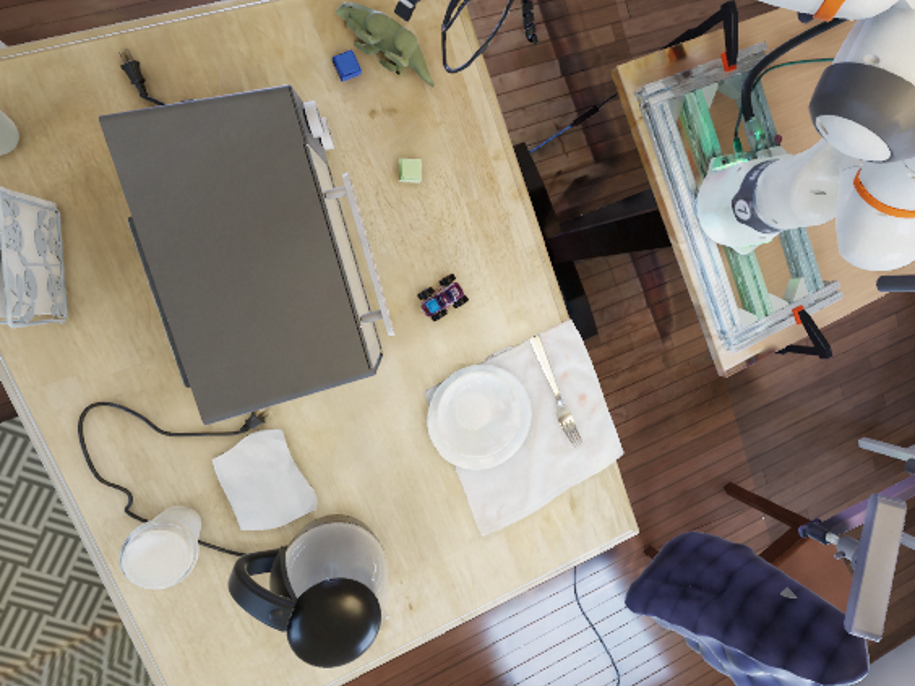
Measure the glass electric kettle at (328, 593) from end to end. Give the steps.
True size ≈ 17.6 cm
Edge pixels: (265, 624), (387, 564)
Size in pixels = √((387 - 265)² + (624 - 564)²) = 136 px
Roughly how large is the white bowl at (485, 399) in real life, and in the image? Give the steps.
True size ≈ 13.7 cm
Edge pixels: (478, 371), (478, 457)
Size in pixels = 457 - 371 = 86 px
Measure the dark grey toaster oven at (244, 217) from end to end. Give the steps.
True size ≈ 35.6 cm
Edge pixels: (208, 97), (298, 398)
Size in pixels = √((298 - 208)² + (398 - 97)²) = 314 px
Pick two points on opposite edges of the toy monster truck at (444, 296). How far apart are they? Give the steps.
True size ≈ 7.0 cm
Edge pixels: (422, 310), (460, 286)
Size in pixels = √((460 - 422)² + (310 - 286)²) = 45 px
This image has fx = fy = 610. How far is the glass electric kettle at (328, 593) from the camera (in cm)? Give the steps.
Depth = focal length × true size / size in pixels = 610 × 17.6 / 136 = 78.9 cm
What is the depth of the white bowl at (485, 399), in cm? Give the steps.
Depth = focal length × true size / size in pixels = 610 × 13.7 / 86 = 97.2 cm
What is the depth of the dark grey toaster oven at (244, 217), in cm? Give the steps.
Depth = focal length × true size / size in pixels = 610 × 35.6 / 314 = 69.2 cm
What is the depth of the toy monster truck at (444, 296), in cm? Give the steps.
Depth = focal length × true size / size in pixels = 610 × 7.0 / 45 = 94.9 cm
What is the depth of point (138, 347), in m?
0.864
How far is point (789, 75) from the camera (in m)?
1.200
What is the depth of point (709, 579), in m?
1.451
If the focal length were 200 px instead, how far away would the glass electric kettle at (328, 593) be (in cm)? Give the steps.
Depth = focal length × true size / size in pixels = 200 × 17.6 / 136 = 25.9 cm
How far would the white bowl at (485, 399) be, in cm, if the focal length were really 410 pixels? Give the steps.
Depth = focal length × true size / size in pixels = 410 × 13.7 / 86 = 65.3 cm
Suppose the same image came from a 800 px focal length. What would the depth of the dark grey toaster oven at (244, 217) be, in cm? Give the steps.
Depth = focal length × true size / size in pixels = 800 × 35.6 / 314 = 90.7 cm
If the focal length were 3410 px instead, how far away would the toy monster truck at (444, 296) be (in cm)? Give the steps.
Depth = focal length × true size / size in pixels = 3410 × 7.0 / 45 = 530.4 cm
